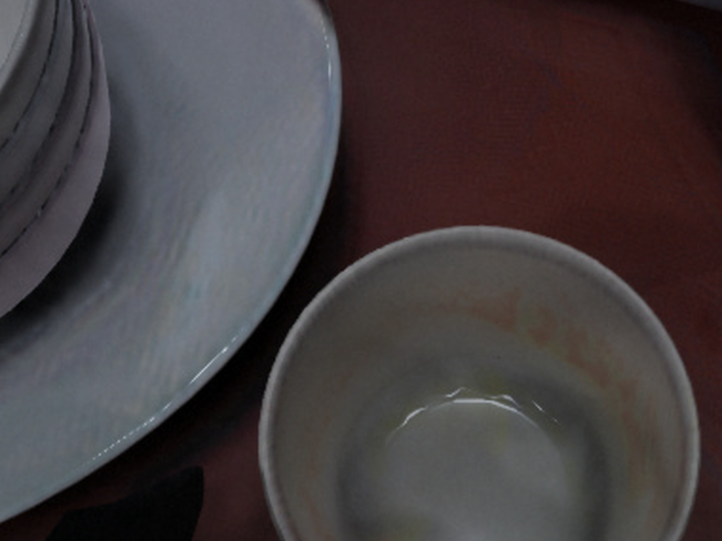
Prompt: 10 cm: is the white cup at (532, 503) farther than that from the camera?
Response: yep

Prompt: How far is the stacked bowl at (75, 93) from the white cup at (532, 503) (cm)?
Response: 12.6 cm

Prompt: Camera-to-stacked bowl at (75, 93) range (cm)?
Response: 21.2 cm

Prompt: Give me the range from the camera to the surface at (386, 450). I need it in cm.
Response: 24.5 cm

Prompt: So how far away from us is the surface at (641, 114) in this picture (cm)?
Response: 27.9 cm

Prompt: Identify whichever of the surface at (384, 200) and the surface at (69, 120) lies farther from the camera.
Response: the surface at (384, 200)

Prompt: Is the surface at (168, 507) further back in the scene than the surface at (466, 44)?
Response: nope

